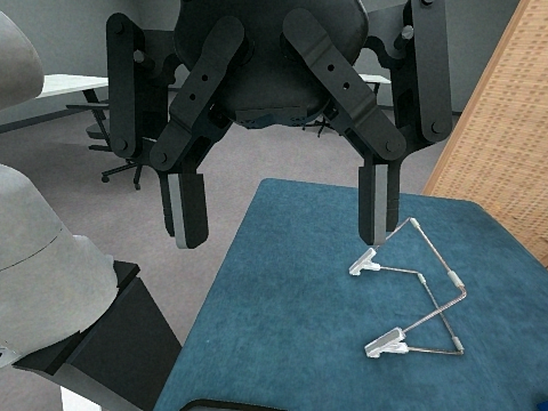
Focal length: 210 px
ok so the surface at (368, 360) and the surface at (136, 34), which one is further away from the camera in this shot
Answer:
Looks like the surface at (368, 360).
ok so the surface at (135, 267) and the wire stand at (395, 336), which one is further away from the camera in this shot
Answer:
Looks like the surface at (135, 267).
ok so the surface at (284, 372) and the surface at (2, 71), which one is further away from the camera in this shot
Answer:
Looks like the surface at (284, 372).
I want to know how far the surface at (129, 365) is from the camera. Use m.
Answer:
About 0.429 meters from the camera.
